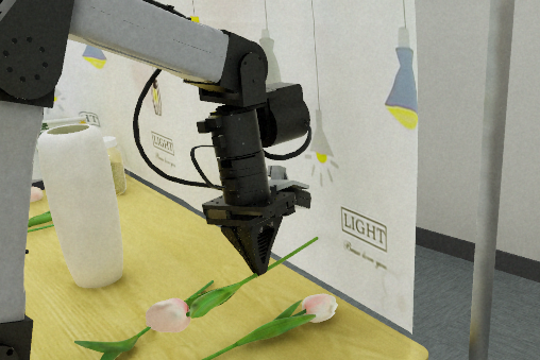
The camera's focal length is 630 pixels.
Q: Tell me how wide the white vase is. A rough figure will do.
A: 9 cm
Q: Looking at this photo, what's the depth of the white vase? A rough figure will do.
A: 91 cm
